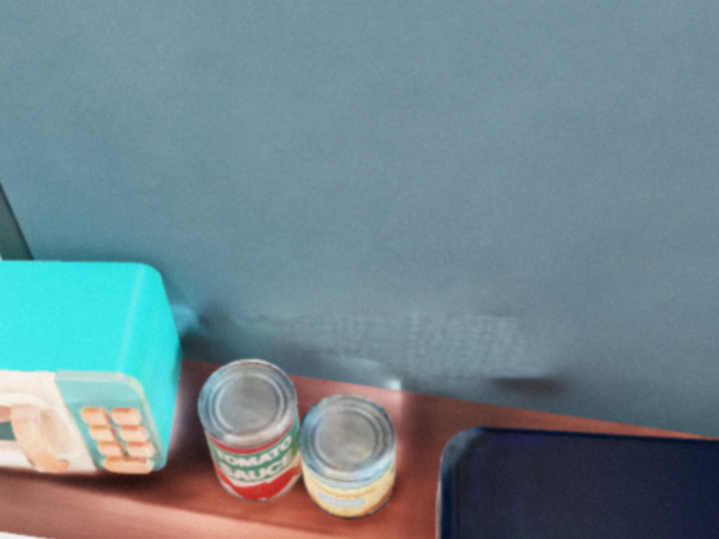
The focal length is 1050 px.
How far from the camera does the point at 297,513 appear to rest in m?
0.726

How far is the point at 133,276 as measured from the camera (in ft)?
2.259

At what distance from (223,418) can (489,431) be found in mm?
171

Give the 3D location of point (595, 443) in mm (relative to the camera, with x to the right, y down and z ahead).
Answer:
(147, 109, 683)

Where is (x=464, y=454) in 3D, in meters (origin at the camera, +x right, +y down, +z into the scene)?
(0.065, 0.117, 0.679)

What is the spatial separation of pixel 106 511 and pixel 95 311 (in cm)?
15.3

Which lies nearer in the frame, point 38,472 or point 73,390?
point 73,390

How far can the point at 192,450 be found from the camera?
75.4 centimetres

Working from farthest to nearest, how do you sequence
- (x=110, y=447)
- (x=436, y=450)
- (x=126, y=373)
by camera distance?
1. (x=436, y=450)
2. (x=110, y=447)
3. (x=126, y=373)

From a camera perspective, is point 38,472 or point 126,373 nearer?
point 126,373

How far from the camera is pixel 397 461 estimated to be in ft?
2.454

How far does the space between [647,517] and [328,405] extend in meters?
0.208

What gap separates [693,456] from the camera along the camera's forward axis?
2.223 feet

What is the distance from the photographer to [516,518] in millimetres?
654

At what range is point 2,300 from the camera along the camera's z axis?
26.72 inches

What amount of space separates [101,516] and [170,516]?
4.9 centimetres

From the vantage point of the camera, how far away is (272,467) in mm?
694

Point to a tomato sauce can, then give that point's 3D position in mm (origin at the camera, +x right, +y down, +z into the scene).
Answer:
(241,424), at (-76, 100, 676)
